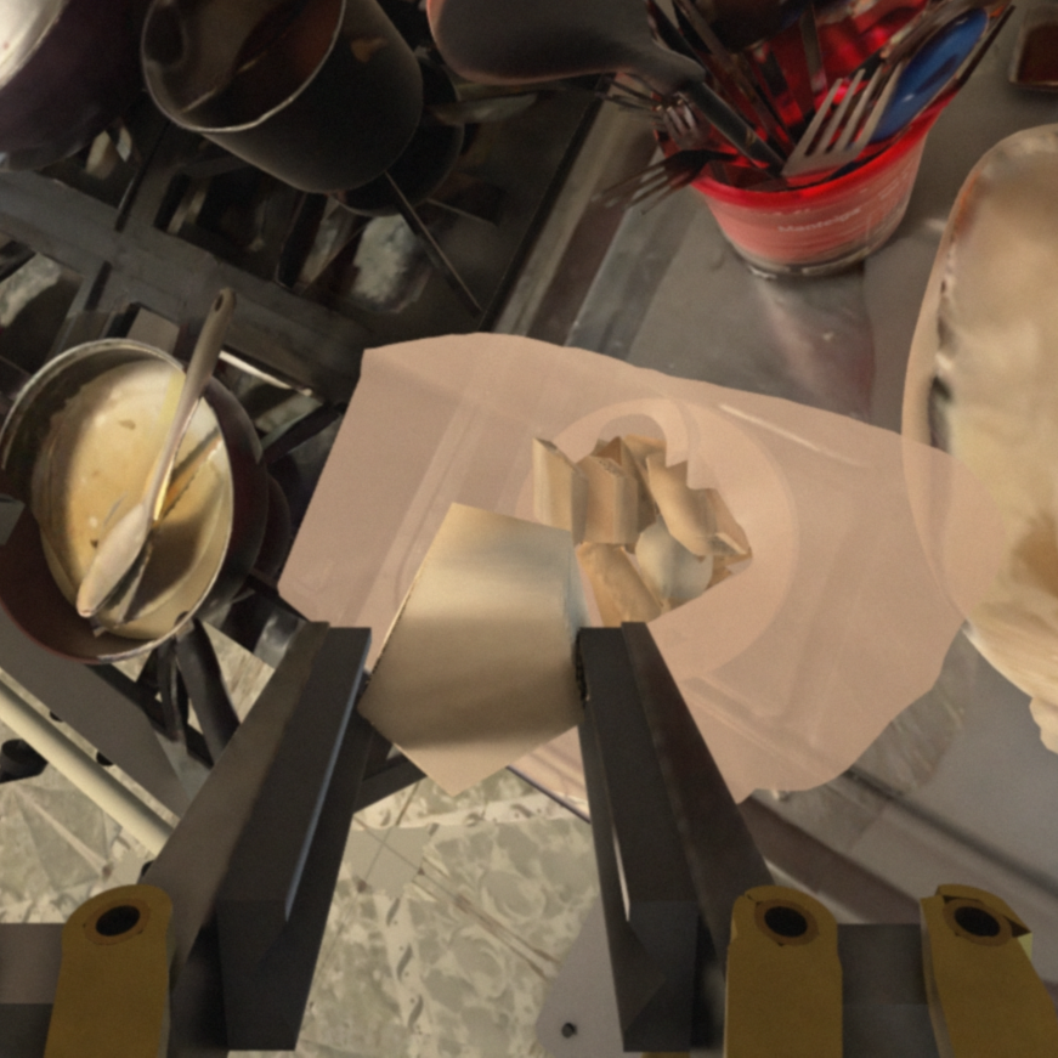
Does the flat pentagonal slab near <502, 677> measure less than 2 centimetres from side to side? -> no
